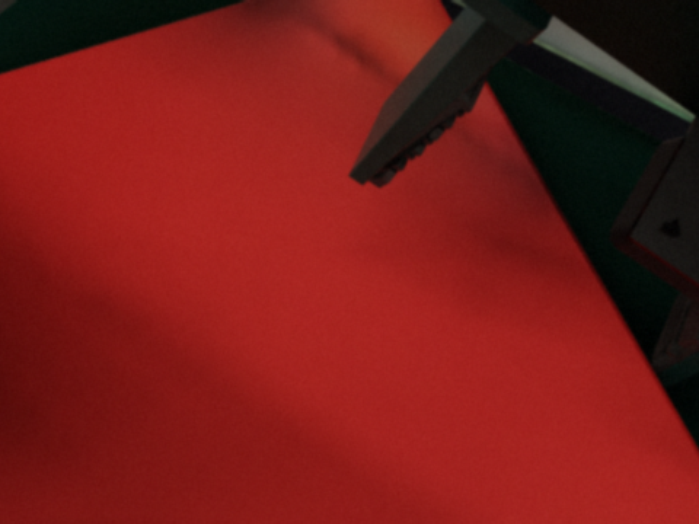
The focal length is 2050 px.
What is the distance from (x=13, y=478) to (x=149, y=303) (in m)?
0.06

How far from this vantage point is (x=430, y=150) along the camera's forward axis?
519 mm

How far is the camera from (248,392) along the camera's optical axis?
47.4 cm

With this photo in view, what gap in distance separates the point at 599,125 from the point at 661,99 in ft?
0.06

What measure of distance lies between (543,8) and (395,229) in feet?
0.42

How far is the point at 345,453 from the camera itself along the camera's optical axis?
46.1 cm

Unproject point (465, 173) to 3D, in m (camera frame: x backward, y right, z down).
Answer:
(-0.512, 0.029, -0.022)

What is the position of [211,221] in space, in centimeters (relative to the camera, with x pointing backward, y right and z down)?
(-50.9, -3.4, -1.0)

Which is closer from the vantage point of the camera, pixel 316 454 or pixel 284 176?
pixel 316 454

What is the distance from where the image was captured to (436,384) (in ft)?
1.55

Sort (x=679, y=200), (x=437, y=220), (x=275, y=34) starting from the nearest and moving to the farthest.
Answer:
(x=679, y=200)
(x=437, y=220)
(x=275, y=34)

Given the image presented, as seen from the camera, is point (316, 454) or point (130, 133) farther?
point (130, 133)

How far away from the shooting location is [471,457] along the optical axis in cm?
45.7

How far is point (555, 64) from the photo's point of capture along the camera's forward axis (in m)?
0.57

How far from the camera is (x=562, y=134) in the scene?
547 millimetres

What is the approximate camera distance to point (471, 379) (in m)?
0.47

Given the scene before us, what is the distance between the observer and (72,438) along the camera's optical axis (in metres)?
0.47

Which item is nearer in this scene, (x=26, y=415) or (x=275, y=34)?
(x=26, y=415)

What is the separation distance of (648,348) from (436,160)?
2.80 inches

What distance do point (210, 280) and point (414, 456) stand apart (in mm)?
73

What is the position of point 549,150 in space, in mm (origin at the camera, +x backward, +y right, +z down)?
(-544, 53, -30)

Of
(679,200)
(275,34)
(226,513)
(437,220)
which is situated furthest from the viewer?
(275,34)

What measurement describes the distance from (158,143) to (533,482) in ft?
0.47
